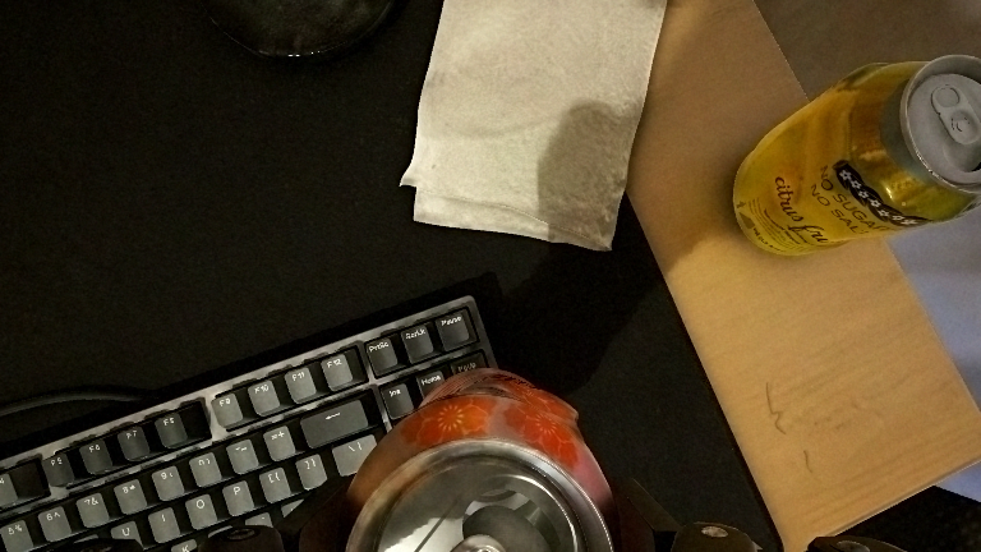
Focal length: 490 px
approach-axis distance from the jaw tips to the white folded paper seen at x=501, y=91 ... 14.3 cm
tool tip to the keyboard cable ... 25.7 cm
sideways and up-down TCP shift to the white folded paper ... Right 0.9 cm; up 19.2 cm
